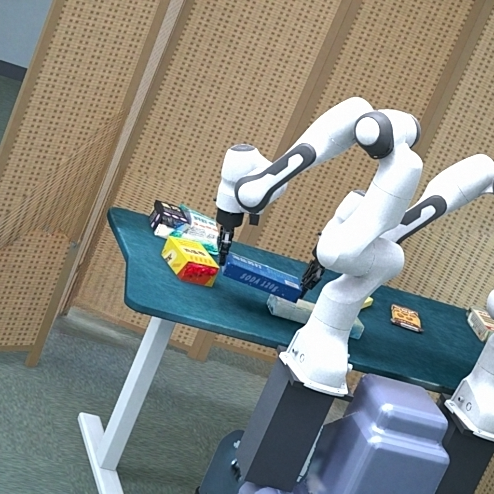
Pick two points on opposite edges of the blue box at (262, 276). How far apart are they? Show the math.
Real size ≈ 22.8 cm
Edge pixels: (225, 262), (301, 292)
Apparent size = √((301 − 225)² + (292 − 262)²) = 82 px
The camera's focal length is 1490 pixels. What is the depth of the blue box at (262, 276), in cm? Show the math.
Distance = focal length × real size ÷ apparent size = 1490 × 22.8 ÷ 82 = 414.3 cm
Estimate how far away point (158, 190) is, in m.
5.33
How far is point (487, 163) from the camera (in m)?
4.02
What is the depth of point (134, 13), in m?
4.51
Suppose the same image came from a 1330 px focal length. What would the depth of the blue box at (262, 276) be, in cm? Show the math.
Distance = focal length × real size ÷ apparent size = 1330 × 22.8 ÷ 82 = 369.8 cm
